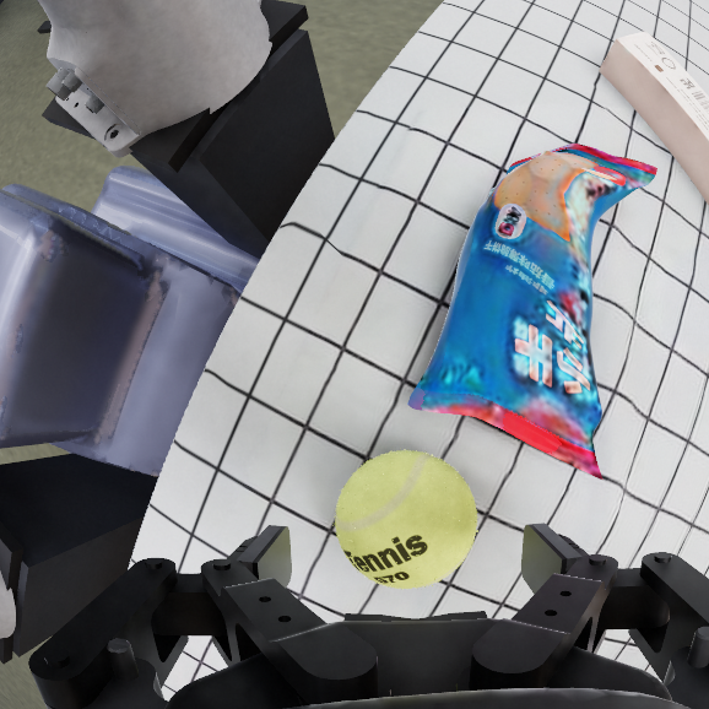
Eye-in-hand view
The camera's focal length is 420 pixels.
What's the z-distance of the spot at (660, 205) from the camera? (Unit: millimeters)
218 mm
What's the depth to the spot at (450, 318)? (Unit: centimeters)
19.6 cm
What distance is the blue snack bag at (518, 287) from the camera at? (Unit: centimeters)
17.3 cm
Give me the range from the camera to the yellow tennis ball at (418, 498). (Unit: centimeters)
16.0 cm
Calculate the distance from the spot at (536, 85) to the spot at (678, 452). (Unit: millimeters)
273 mm
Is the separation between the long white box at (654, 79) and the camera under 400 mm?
yes
